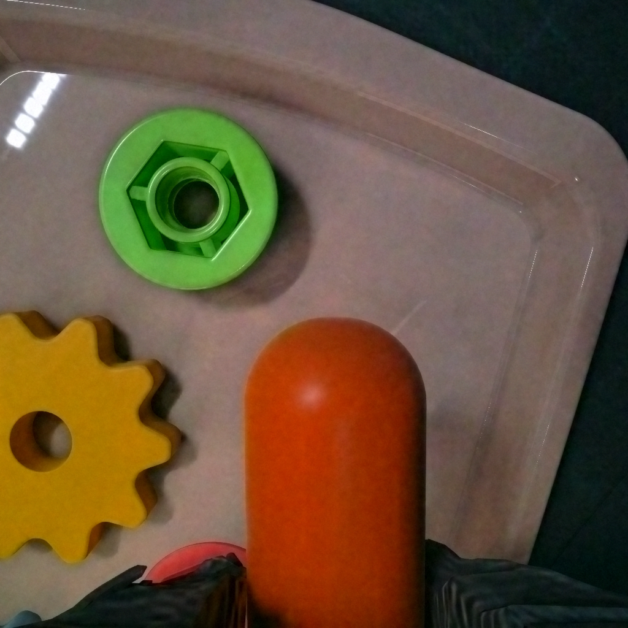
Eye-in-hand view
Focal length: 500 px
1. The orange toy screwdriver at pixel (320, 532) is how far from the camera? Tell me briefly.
Maybe 1.8 inches.
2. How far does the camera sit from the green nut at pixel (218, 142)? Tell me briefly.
Estimated at 3.7 inches.
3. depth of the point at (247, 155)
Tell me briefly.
It's about 3.7 inches away.
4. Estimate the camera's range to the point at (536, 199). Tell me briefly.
It's 4.1 inches away.
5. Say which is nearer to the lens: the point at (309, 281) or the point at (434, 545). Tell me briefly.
The point at (434, 545).
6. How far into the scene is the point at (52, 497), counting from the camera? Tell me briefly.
Depth: 4.0 inches.
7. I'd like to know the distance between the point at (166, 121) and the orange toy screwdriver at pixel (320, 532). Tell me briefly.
It's about 3.1 inches.
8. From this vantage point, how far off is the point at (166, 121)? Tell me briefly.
Depth: 3.7 inches.
